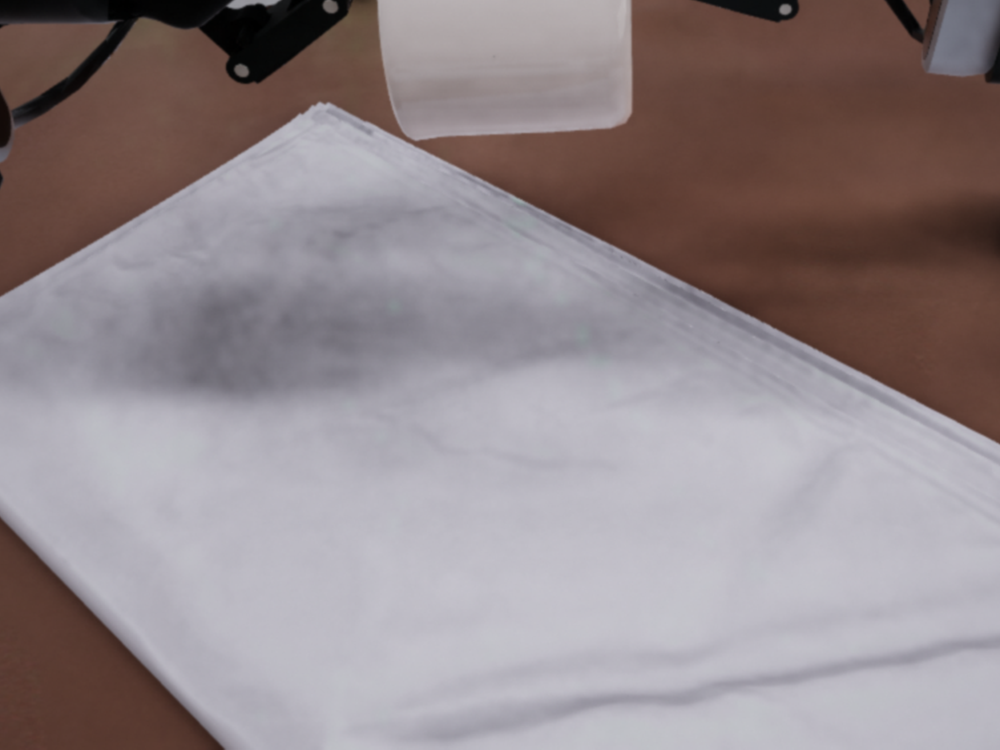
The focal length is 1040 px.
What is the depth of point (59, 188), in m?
0.736
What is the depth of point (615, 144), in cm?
75.8
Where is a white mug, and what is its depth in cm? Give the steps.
Location: (464, 45)
Edges: (379, 19), (631, 4)
Size in the image = sqrt((631 - 379)^2 + (19 - 4)^2) = 252 px
Physical size ≈ 8.4 cm
Depth = focal length * physical size / size in the image = 1040 * 8.4 / 252 = 34.7 cm
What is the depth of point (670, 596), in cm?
48.2
